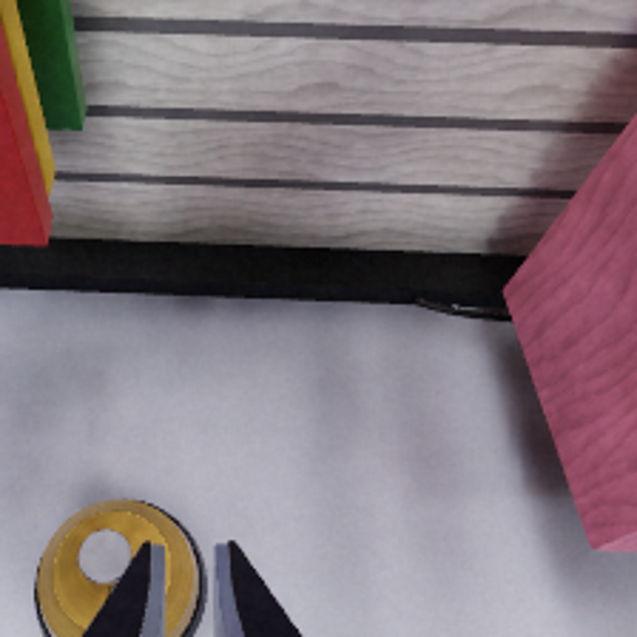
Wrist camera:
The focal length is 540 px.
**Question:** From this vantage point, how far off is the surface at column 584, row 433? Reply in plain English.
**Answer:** Roughly 6.8 in from the viewpoint.

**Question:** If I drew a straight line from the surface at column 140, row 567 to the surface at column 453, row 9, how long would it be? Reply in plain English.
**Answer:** I get 6.4 in.

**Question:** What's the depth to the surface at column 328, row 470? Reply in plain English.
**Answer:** Maybe 7.4 in.

